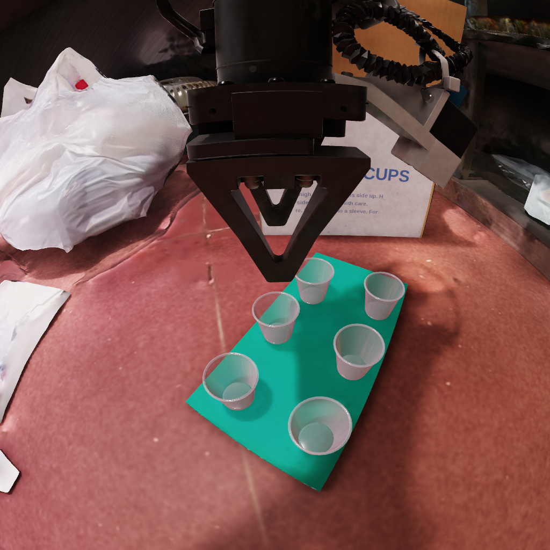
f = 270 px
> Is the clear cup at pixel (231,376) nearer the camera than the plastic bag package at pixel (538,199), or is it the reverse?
In the comparison between the clear cup at pixel (231,376) and the plastic bag package at pixel (538,199), the closer to the camera is the clear cup.
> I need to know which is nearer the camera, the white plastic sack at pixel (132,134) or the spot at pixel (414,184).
Between the white plastic sack at pixel (132,134) and the spot at pixel (414,184), the one more in the foreground is the spot at pixel (414,184).
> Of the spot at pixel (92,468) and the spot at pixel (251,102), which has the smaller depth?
Comparing the spot at pixel (92,468) with the spot at pixel (251,102), the nearer to the camera is the spot at pixel (251,102).
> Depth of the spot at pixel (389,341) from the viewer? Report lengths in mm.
The estimated depth of the spot at pixel (389,341) from the camera is 237mm.
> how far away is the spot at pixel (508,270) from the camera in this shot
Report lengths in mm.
The distance from the camera to the spot at pixel (508,270) is 309mm.
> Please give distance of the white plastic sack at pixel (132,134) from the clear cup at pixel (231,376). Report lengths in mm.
The white plastic sack at pixel (132,134) and the clear cup at pixel (231,376) are 437mm apart.
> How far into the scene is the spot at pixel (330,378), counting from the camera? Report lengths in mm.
The distance from the camera to the spot at pixel (330,378) is 215mm.
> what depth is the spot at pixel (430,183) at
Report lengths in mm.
The distance from the camera to the spot at pixel (430,183) is 318mm.
